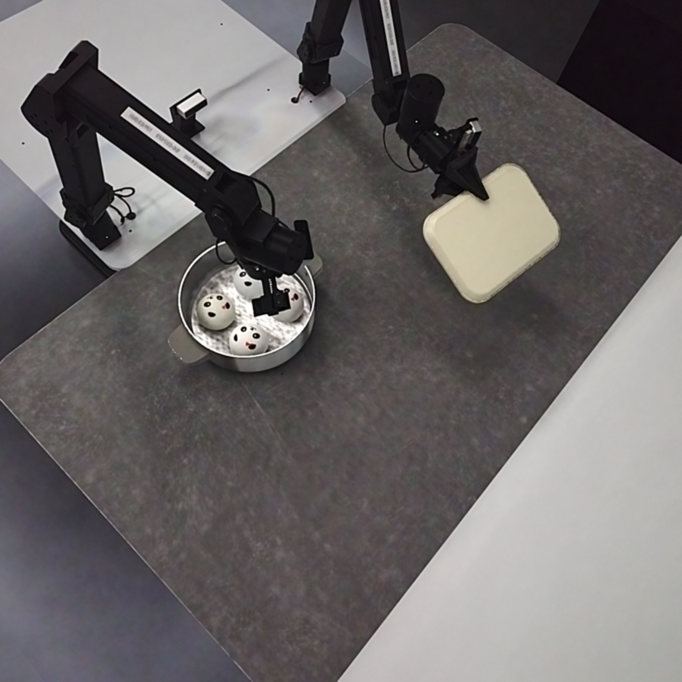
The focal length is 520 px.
Q1. Give me the depth of the beige tray seen at column 464, row 246.
A1. The depth is 0.863 m.

Q2. Give me the depth of the panda bun seen at column 211, row 306.
A2. The depth is 0.947 m.

Q3. Give me the depth of pixel column 343, row 153.
A3. The depth is 1.170 m.

Q4. Give me the depth of pixel column 547, row 500.
A4. The depth is 0.554 m.

Q5. Give me the depth of pixel column 357, row 500.
A5. The depth is 0.879 m.

Q6. Give me the depth of pixel column 313, row 129.
A6. The depth is 1.192 m.

